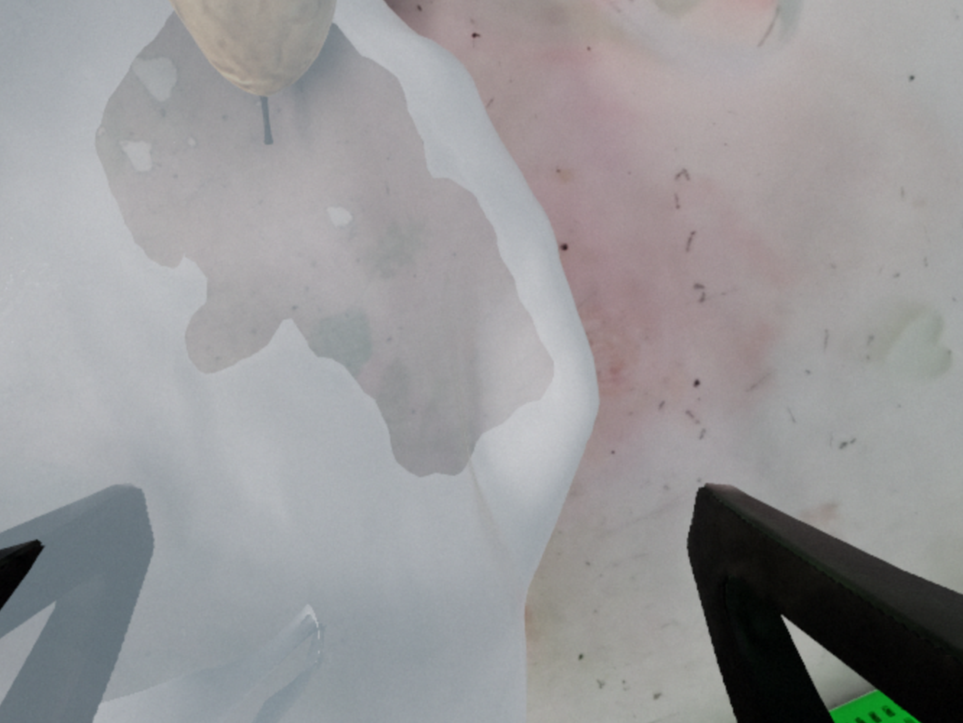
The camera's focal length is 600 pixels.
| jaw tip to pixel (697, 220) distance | 23.9 centimeters |
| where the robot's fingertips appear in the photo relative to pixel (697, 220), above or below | below |
